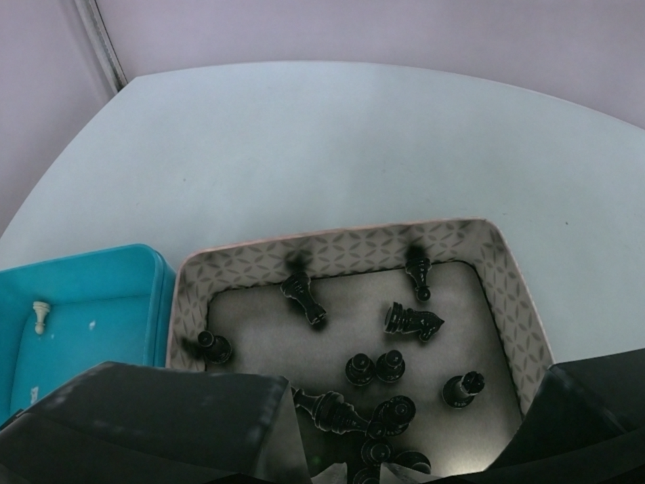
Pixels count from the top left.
The end effector reaches the black chessman seen at 402,413 with its fingertips after moving 15 mm to the right, 14 mm up and 13 mm forward.
The gripper's vertical error to point 108,300, expressed in its own frame, is 27 mm up.
Compared with the jaws, point 108,300 is off to the left.
Lining my fingers up with point 435,440 takes a sideways move of 39 mm to the right.
Measured sideways from the fingers, the position of point 417,266 is 34 mm to the right.
Counting only the direction the gripper points, point 435,440 is ahead of the jaw tips by 33 mm.
